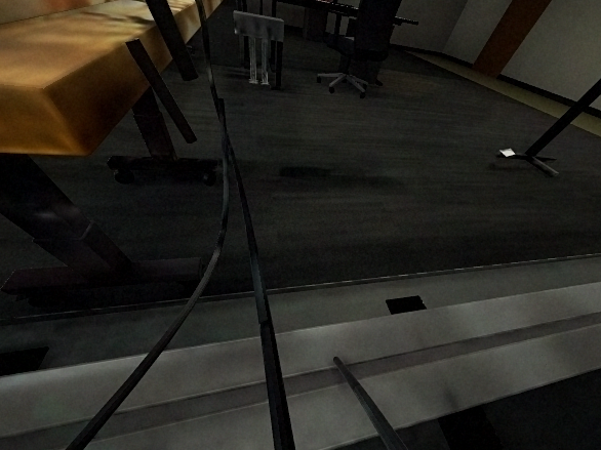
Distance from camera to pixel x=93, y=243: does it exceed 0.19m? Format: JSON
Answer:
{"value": true}
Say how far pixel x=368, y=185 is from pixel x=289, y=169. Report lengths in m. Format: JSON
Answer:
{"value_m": 0.490}
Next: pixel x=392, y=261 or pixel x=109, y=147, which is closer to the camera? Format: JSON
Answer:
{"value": "pixel x=392, y=261"}
